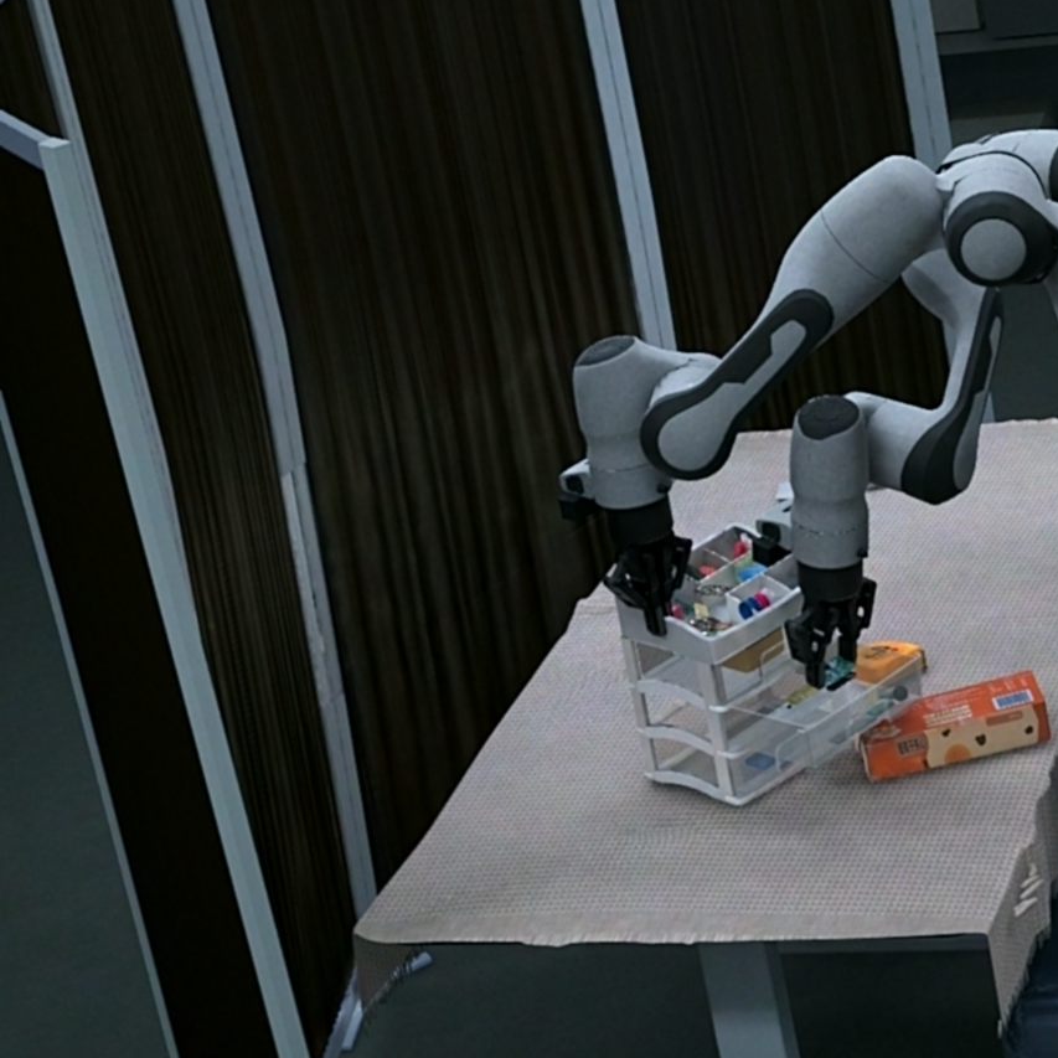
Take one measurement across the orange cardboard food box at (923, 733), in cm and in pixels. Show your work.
True size ≈ 22.2 cm
Opposite edges: (857, 750), (1045, 703)
Apparent size = √((1045 − 857)² + (750 − 703)²) = 194 px
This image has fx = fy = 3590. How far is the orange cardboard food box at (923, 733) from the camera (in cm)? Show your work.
Distance from the camera = focal length × true size ÷ apparent size = 3590 × 22.2 ÷ 194 = 410.8 cm
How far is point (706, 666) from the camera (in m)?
4.050
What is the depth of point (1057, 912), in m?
4.491
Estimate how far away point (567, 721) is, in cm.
439.9
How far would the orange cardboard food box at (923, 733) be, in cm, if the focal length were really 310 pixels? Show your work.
Distance from the camera = focal length × true size ÷ apparent size = 310 × 22.2 ÷ 194 = 35.5 cm
